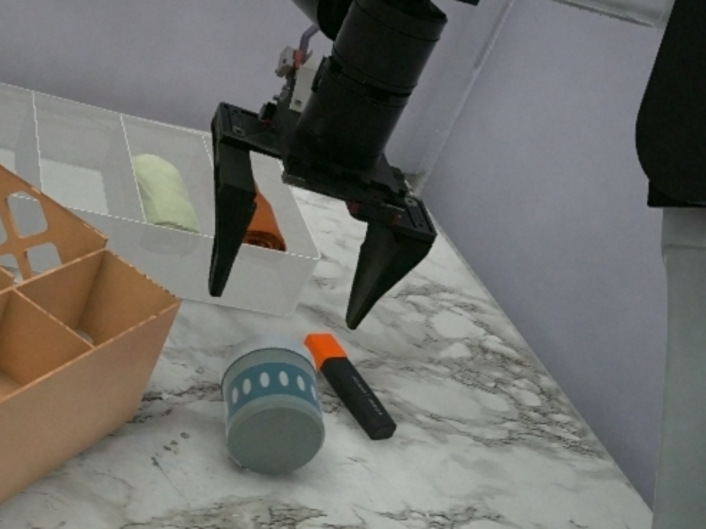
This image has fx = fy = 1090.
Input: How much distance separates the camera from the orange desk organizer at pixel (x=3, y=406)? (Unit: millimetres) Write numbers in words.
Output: Five hundred twenty-four millimetres.
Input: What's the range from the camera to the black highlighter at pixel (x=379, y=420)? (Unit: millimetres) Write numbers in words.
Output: Seven hundred seventy millimetres.
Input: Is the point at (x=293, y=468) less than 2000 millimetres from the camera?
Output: Yes.
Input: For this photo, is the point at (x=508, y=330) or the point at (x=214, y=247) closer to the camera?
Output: The point at (x=214, y=247).
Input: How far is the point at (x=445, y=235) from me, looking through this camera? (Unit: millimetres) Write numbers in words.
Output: One thousand one hundred twenty-three millimetres.
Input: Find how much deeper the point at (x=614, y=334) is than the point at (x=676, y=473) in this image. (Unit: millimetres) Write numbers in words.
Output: Four hundred ninety-five millimetres.
